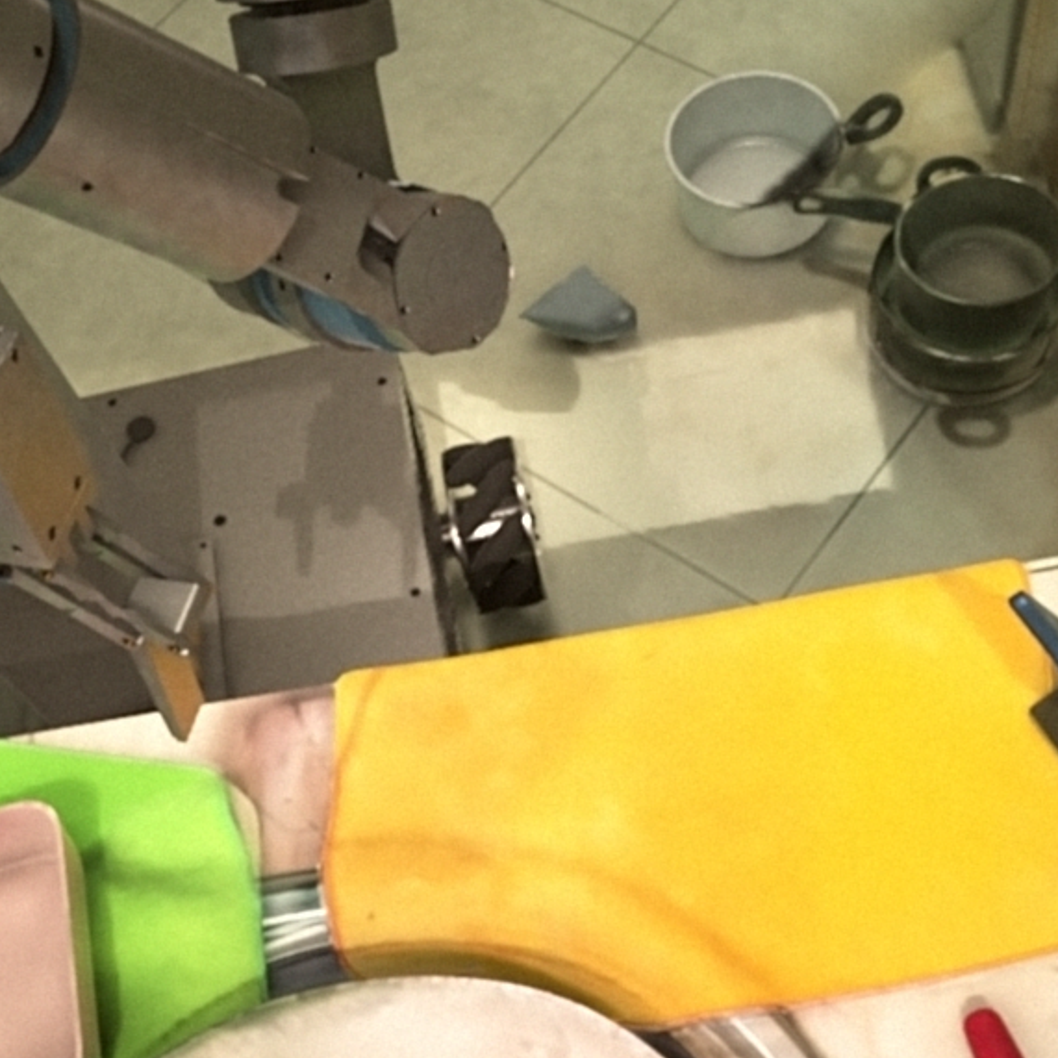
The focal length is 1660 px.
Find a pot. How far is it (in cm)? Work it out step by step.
Pixel: (756, 151)
Edges: (759, 255), (793, 76)
Apparent span = sqrt((793 - 759)^2 + (255 - 76)^2) = 182 px
True span: about 21.7 cm
Distance from the camera = focal length * true span / apparent span = 1660 * 21.7 / 182 = 197.9 cm
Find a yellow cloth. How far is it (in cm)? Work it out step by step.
Pixel: (512, 845)
Edges: (320, 884), (1057, 758)
Apparent span = sqrt((1057 - 320)^2 + (884 - 758)^2) = 748 px
True span: about 34.6 cm
Distance from the camera = focal length * true span / apparent span = 1660 * 34.6 / 748 = 76.8 cm
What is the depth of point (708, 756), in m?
0.788
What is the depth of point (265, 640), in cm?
145.8
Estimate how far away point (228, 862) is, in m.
0.789
